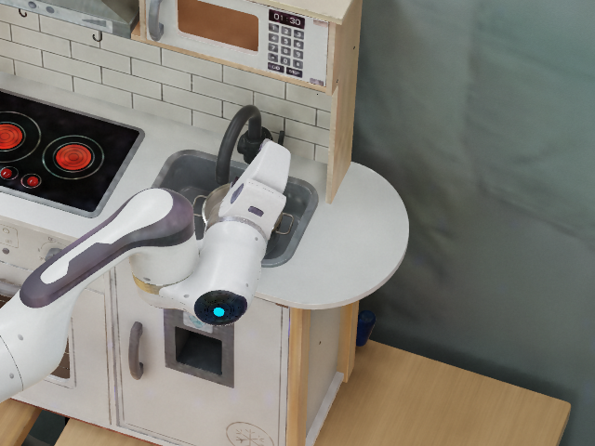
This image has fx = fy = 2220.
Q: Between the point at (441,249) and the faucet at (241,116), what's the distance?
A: 50 centimeters or so.
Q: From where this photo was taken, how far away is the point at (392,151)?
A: Approximately 344 centimeters.
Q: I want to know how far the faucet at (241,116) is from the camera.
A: 326 centimeters, roughly.
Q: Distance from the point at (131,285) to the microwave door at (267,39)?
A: My estimate is 47 centimeters.
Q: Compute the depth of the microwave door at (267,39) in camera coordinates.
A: That's 310 centimeters.
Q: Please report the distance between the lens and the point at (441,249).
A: Somewhere near 359 centimeters.
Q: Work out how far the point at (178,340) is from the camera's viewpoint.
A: It's roughly 341 centimeters from the lens.
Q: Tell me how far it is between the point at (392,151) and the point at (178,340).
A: I'd say 44 centimeters.
